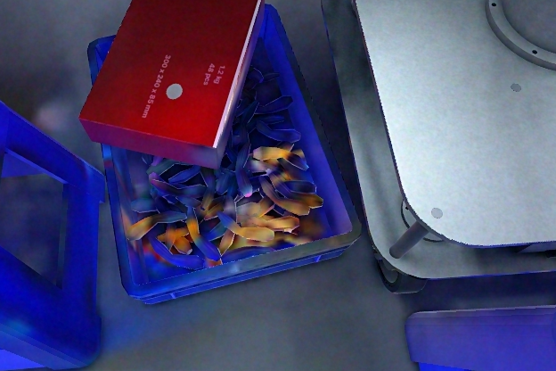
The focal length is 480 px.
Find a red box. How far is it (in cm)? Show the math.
Pixel: (166, 27)
Endpoints: (111, 44), (243, 84)
Size in pixels = √((243 - 111)² + (84 - 44)²) = 138 px
Actual size ≈ 26.3 cm
Distance = focal length · actual size / size in pixels = 480 · 26.3 / 138 = 91.5 cm
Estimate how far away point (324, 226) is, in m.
0.907
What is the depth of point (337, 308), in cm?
90.0
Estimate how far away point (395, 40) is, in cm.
65.8
